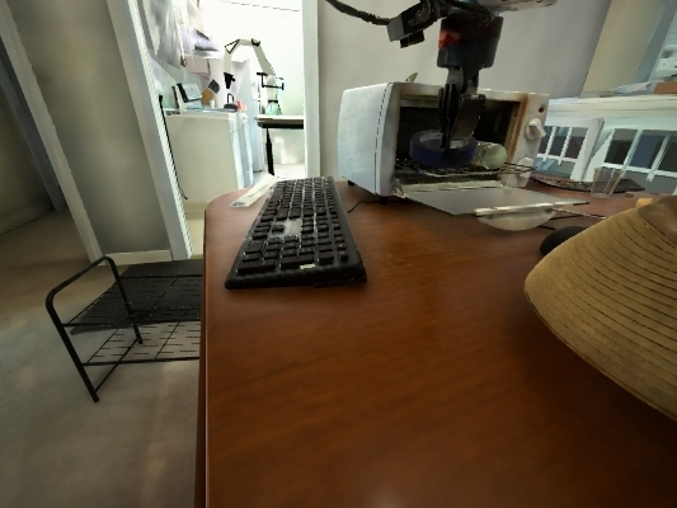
Prompt: What is the true 3D distance from the spot at (301, 260) to the small glass located at (602, 184)? Reply in plain English.
Response: Close to 734 millimetres.

Prompt: depth from camera for the metal rack located at (57, 320)
Reply in plain English.
Response: I'd estimate 909 millimetres.

Prompt: how about the spot at (586, 351), is it farther than 100 millimetres from the camera
(Y/N)
Response: Y

Prompt: Determine the distance from the blue tape roll located at (431, 144) to the spot at (586, 351). Reply in plain English.
Response: roughly 450 millimetres

Prompt: Calculate the distance from the metal rack located at (57, 320) to the black keyboard located at (318, 231). Reply in plain English.
Response: It's about 1009 millimetres.

